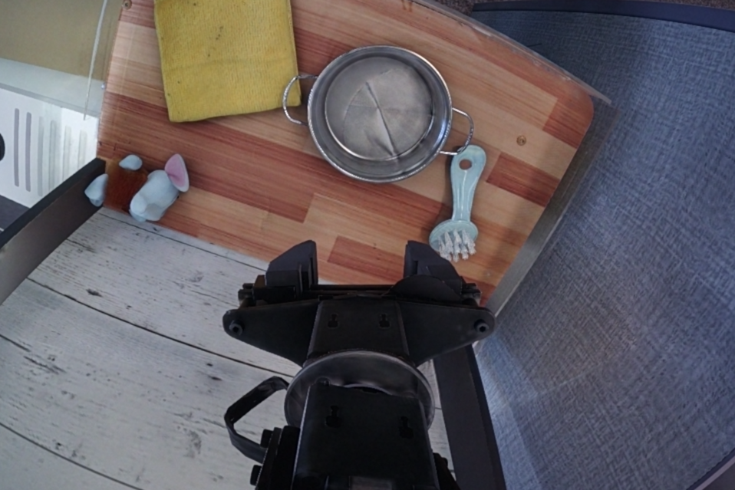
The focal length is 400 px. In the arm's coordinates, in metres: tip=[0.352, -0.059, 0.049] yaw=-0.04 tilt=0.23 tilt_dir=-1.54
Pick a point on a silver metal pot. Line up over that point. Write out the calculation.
Silver metal pot: pixel (410, 104)
Where the gripper would land: (356, 177)
Error right in the picture ≈ 0.039 m
Error up in the picture ≈ 0.058 m
Picture right, in the arm's axes = (cos(yaw), sin(yaw)) = (cos(-0.04), sin(-0.04)) = (0.999, -0.040)
Picture up, in the arm's axes = (-sin(yaw), cos(yaw)) = (0.040, 0.999)
Move = error right × picture right + error up × picture up = 0.039 × (0.999, -0.040) + 0.058 × (0.040, 0.999) = (0.041, 0.056) m
Target = tip + move = (0.352, -0.059) + (0.041, 0.056) = (0.393, -0.003) m
Distance to move = √(0.041² + 0.056²) = 0.069 m
Already lined up (within 0.02 m)? 0.069 ≥ 0.02, so no
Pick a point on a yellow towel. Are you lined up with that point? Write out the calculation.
Yellow towel: pixel (199, 44)
Where the gripper would land: (356, 177)
Error right in the picture ≈ -0.112 m
Error up in the picture ≈ 0.110 m
Picture right, in the arm's axes = (cos(yaw), sin(yaw)) = (cos(-0.04), sin(-0.04)) = (0.999, -0.040)
Picture up, in the arm's axes = (-sin(yaw), cos(yaw)) = (0.040, 0.999)
Move = error right × picture right + error up × picture up = -0.112 × (0.999, -0.040) + 0.110 × (0.040, 0.999) = (-0.107, 0.114) m
Target = tip + move = (0.352, -0.059) + (-0.107, 0.114) = (0.245, 0.055) m
Distance to move = √((-0.107)² + 0.114²) = 0.156 m
Lined up (within 0.02 m)? 0.156 ≥ 0.02, so no
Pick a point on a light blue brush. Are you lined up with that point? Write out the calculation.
Light blue brush: pixel (456, 235)
Where the gripper would land: (356, 177)
Error right in the picture ≈ 0.077 m
Error up in the picture ≈ -0.038 m
Picture right, in the arm's axes = (cos(yaw), sin(yaw)) = (cos(-0.04), sin(-0.04)) = (0.999, -0.040)
Picture up, in the arm's axes = (-sin(yaw), cos(yaw)) = (0.040, 0.999)
Move = error right × picture right + error up × picture up = 0.077 × (0.999, -0.040) + (-0.038) × (0.040, 0.999) = (0.075, -0.041) m
Target = tip + move = (0.352, -0.059) + (0.075, -0.041) = (0.427, -0.100) m
Distance to move = √(0.075² + (-0.041)²) = 0.085 m
Lined up (within 0.02 m)? 0.085 ≥ 0.02, so no
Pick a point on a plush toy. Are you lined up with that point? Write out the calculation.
Plush toy: pixel (140, 195)
Where the gripper would land: (356, 177)
Error right in the picture ≈ -0.171 m
Error up in the picture ≈ 0.001 m
Picture right, in the arm's axes = (cos(yaw), sin(yaw)) = (cos(-0.04), sin(-0.04)) = (0.999, -0.040)
Picture up, in the arm's axes = (-sin(yaw), cos(yaw)) = (0.040, 0.999)
Move = error right × picture right + error up × picture up = -0.171 × (0.999, -0.040) + 0.001 × (0.040, 0.999) = (-0.171, 0.008) m
Target = tip + move = (0.352, -0.059) + (-0.171, 0.008) = (0.181, -0.051) m
Distance to move = √((-0.171)² + 0.008²) = 0.171 m
Lined up (within 0.02 m)? 0.171 ≥ 0.02, so no
